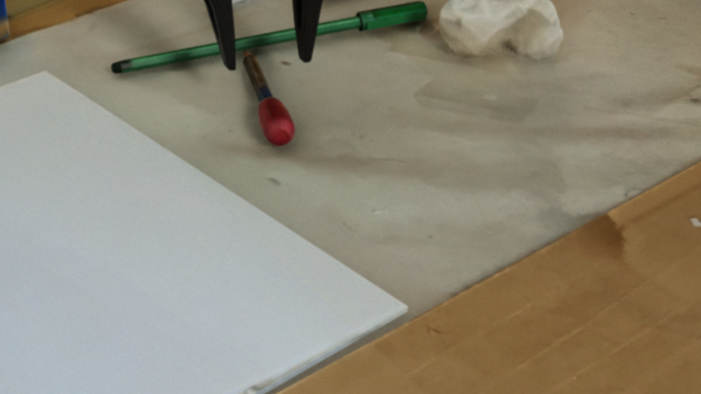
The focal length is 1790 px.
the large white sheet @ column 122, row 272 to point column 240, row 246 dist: 51 mm
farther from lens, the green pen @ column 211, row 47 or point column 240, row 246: the green pen @ column 211, row 47
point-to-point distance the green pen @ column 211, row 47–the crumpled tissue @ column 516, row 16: 153 mm
